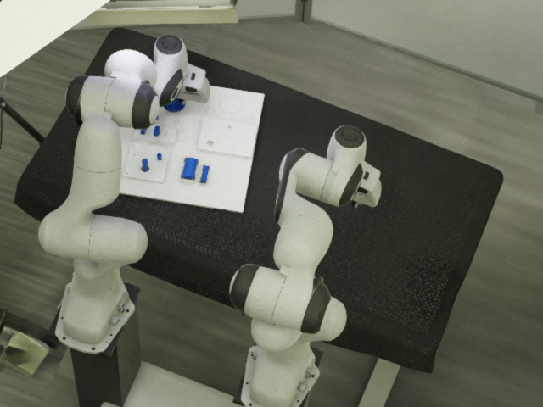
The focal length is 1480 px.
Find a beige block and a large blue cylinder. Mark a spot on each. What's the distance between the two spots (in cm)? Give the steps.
Beige block: at (24, 356), depth ≈ 448.0 cm
Large blue cylinder: at (191, 170), depth ≈ 395.6 cm
Offset in the image plane ≈ 76.8 cm
Depth offset = 448.0 − 395.6 = 52.4 cm
Straight-line distance = √(offset in the image plane² + depth offset²) = √(76.8² + 52.4²) = 93.0 cm
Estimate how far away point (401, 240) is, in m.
3.93
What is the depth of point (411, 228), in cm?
395.0
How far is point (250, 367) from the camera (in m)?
3.71
